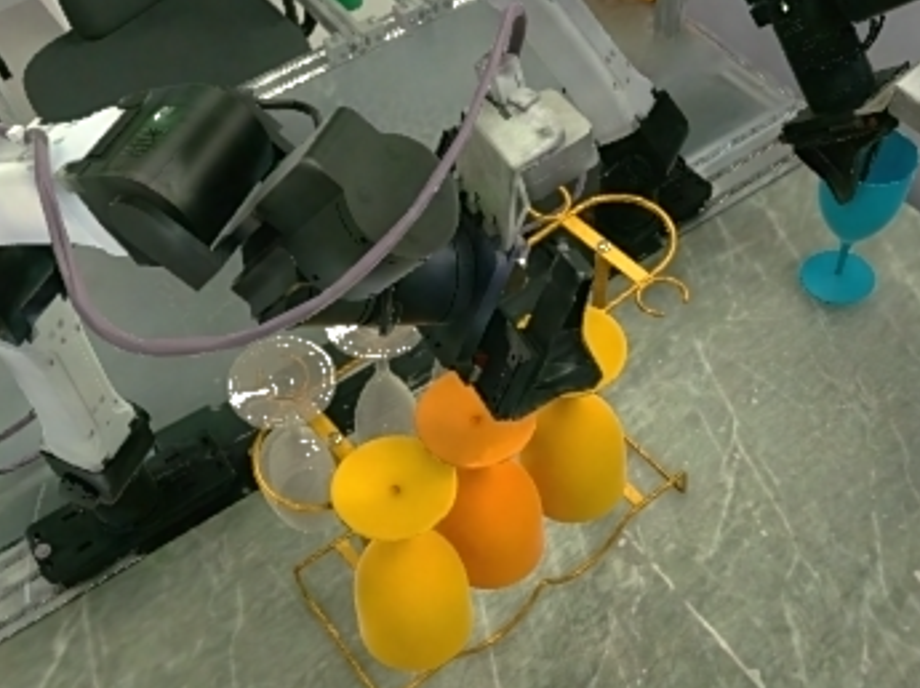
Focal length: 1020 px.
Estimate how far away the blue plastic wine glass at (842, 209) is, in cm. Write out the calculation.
True span ≈ 6.7 cm
Edge pixels: (819, 201), (887, 226)
Apparent span = √((887 - 819)² + (226 - 201)²) = 72 px
Distance from the camera = focal length × true span / apparent span = 1020 × 6.7 / 72 = 94.9 cm
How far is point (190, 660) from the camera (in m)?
0.921
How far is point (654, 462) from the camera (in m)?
0.977
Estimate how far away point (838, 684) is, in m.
0.850
